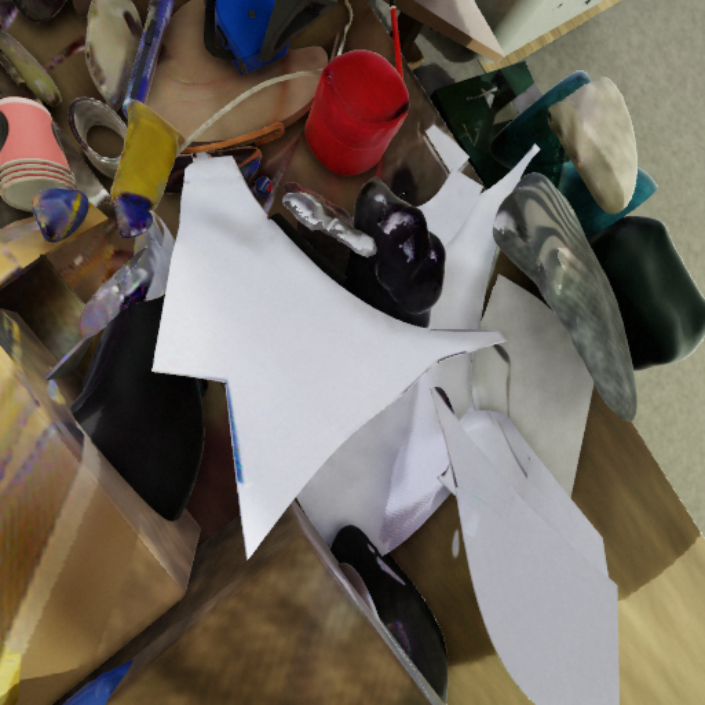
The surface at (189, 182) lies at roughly 35.2 centimetres from the camera.
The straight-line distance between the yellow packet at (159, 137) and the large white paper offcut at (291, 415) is 23.1 centimetres.
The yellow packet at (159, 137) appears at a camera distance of 31.1 centimetres.
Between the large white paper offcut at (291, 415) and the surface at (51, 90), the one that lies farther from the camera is the surface at (51, 90).
